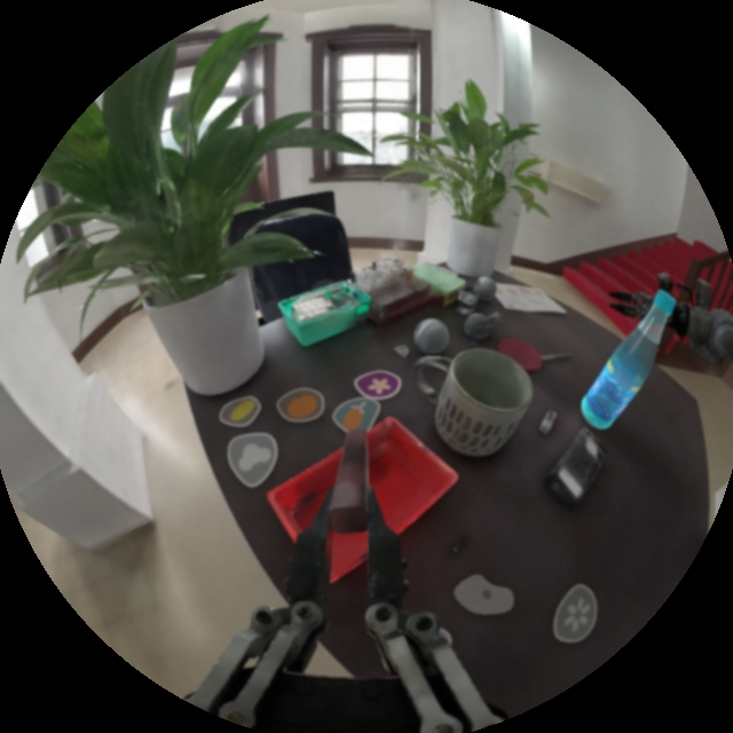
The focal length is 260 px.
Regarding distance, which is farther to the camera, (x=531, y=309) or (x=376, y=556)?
(x=531, y=309)

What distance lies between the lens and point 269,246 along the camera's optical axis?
0.217 meters

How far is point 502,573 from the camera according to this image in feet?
0.576

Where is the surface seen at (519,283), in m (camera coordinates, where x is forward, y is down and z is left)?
(0.684, -0.255, -0.470)

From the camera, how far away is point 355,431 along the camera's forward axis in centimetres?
20.4

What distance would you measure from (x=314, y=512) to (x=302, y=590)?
183mm

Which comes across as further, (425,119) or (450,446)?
(425,119)

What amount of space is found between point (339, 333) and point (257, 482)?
11.40 inches

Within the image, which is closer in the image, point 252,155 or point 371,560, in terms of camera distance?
point 371,560

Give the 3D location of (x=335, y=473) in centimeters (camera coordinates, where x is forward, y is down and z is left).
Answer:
(24.4, 10.6, 3.1)

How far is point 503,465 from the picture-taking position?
269mm

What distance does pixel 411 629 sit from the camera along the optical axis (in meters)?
0.051

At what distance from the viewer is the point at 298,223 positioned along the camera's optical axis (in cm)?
76.6

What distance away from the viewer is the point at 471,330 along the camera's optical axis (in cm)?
45.2

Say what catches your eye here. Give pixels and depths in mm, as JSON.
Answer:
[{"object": "water bottle", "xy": [630, 354], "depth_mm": 218}, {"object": "sticker", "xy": [357, 419], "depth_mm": 322}, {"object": "brown flat case", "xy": [389, 307], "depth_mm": 474}, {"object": "potted plant", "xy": [463, 252], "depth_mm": 646}, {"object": "grey green patterned mug", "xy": [477, 411], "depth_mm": 231}, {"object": "dark reddish bar", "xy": [349, 521], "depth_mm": 98}]

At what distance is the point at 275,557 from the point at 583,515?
34.9 centimetres

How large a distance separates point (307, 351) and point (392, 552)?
374 millimetres

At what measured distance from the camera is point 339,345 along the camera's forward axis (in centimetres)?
43.7
